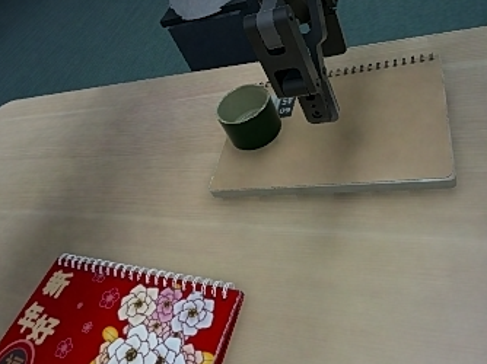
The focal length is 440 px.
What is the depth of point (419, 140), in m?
0.353
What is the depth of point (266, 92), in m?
0.422
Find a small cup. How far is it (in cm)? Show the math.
Location: (252, 112)
Endpoints: (224, 129), (274, 104)
Apparent span = √((274 − 224)² + (129 − 104)²) = 56 px
Real span ≈ 5.3 cm
Depth = focal length × real span / apparent span = 440 × 5.3 / 56 = 41.6 cm
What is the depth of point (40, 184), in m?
0.576
